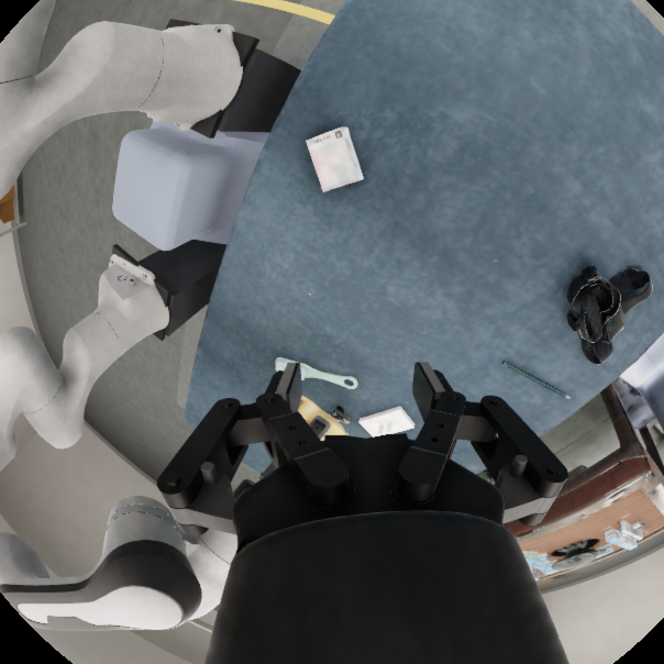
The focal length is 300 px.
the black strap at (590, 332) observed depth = 0.35 m.
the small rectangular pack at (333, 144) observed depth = 0.32 m.
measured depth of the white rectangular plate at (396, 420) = 0.57 m.
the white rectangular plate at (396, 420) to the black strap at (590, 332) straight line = 0.39 m.
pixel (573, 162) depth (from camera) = 0.25 m.
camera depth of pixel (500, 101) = 0.25 m.
